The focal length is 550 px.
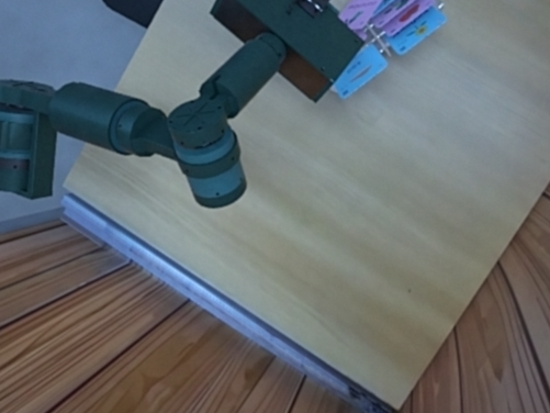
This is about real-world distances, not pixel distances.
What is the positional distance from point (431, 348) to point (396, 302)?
93 mm

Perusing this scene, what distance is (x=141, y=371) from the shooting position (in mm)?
826

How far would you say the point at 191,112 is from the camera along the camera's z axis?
0.497m

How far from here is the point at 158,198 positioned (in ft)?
3.249

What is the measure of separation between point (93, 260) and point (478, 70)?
733mm

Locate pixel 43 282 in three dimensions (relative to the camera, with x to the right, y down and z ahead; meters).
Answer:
(-0.345, 0.110, 0.905)

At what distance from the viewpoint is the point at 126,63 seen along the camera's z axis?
177.0 centimetres

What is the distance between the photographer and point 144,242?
105.6 cm

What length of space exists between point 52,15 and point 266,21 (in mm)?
1506

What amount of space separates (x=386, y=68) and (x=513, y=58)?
0.650ft

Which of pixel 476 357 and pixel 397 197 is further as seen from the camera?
pixel 397 197

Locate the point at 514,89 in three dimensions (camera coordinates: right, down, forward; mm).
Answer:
(375, -182, 804)

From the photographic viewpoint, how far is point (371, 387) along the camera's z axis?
940 mm

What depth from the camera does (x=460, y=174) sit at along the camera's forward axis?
2.777 feet

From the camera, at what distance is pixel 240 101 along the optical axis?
1.675 feet

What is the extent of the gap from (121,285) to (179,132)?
582 mm

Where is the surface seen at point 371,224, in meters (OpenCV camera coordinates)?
(0.161, 0.028, 0.898)

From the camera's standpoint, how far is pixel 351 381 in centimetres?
99.1

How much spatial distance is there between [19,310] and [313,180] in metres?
0.456
